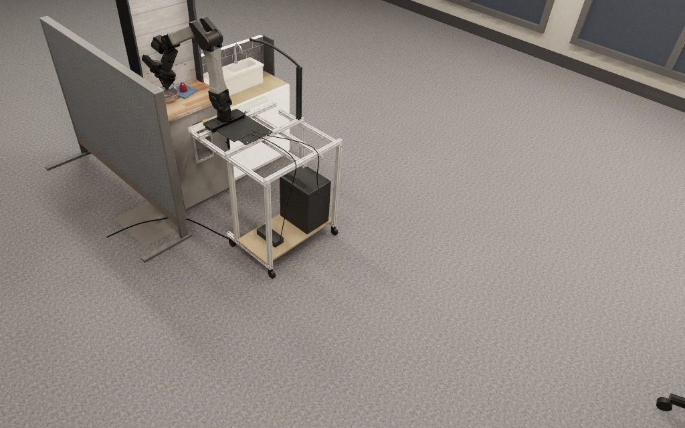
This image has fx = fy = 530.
Looking through the camera, pixel (341,194) is about 10.1 feet away.
The vector from pixel (69,156) to pixel (221,406) has a length of 6.5 feet.
Pixel (221,406) appears at a camera distance of 6.7 feet.
The distance between the camera and pixel (358,267) comes out to 8.7 feet.
In camera coordinates, pixel (72,296) has a depth of 7.8 feet.
Looking at pixel (69,156) and pixel (475,370), the one further back is pixel (69,156).
